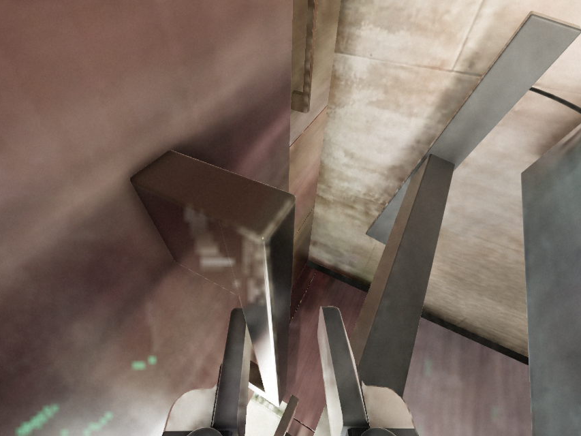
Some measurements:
Q: depth from camera for the surface at [195, 295]
Measure in m. Digits only.
A: 0.101
Q: What's the straight distance from the surface at [207, 247] over to the surface at [481, 352]? Measure in m. Digits only.
A: 1.404
Q: Is the surface at [572, 111] farther from the camera than the surface at [481, 352], or is it the other way around?
A: surface at [481, 352]
